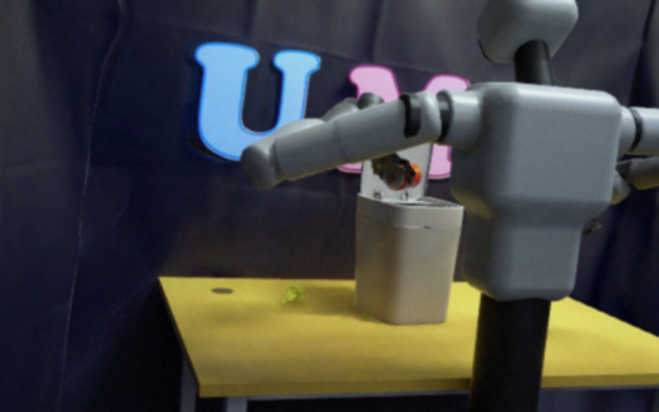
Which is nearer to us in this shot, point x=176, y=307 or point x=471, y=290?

point x=176, y=307

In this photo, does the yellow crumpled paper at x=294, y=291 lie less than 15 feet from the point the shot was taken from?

yep

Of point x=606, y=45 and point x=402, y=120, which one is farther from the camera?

point x=606, y=45

